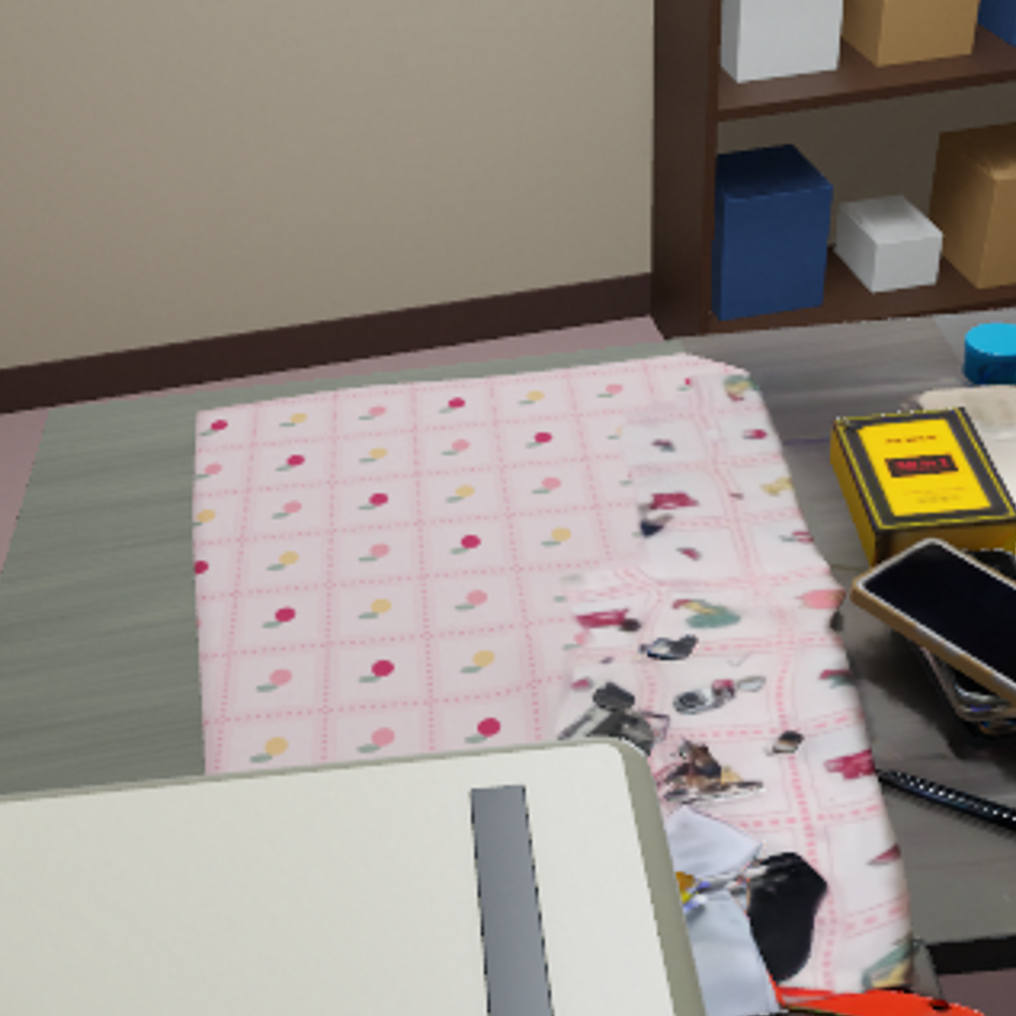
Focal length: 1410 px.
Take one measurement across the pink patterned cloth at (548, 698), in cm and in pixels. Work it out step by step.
Real span ≈ 42.0 cm
Edge pixels: (205, 734), (848, 667)
Apparent span = sqrt((848 - 205)^2 + (734 - 667)^2) = 646 px
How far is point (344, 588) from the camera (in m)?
1.025
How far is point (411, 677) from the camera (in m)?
0.946
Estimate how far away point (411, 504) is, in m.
1.100
